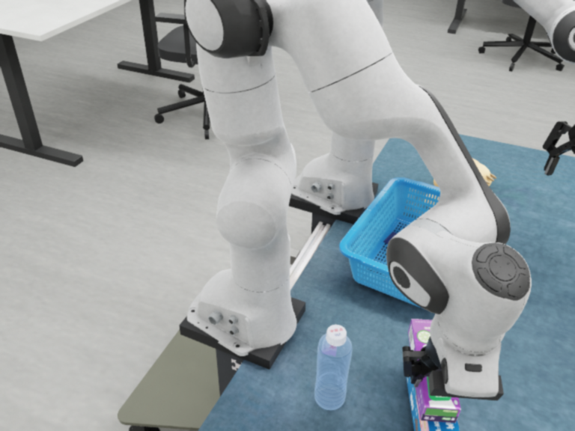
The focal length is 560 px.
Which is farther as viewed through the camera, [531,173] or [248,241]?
[531,173]

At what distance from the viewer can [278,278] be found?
100.9 cm

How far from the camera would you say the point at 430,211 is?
74.4 centimetres

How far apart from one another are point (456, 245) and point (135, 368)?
157.2 cm

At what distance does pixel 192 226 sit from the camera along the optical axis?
261.4cm

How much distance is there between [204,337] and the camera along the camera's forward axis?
110.9 centimetres

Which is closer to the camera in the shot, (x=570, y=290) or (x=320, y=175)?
(x=570, y=290)

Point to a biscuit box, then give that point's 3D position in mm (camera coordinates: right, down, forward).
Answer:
[413, 398], at (223, 323, 990)

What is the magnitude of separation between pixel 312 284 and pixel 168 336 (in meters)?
1.008

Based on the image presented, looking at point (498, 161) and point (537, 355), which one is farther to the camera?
point (498, 161)

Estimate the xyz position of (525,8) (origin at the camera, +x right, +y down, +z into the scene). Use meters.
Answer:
(0.451, -0.393, 1.064)

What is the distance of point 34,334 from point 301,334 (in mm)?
1361

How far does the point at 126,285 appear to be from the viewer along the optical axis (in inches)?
90.37

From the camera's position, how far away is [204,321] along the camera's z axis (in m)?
1.130

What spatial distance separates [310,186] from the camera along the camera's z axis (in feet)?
4.837

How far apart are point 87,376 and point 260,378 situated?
1118 millimetres

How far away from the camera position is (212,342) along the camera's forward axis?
110.7 centimetres

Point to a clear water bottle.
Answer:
(332, 377)

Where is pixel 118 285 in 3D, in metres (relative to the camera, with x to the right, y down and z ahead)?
(-0.691, 0.286, 2.295)
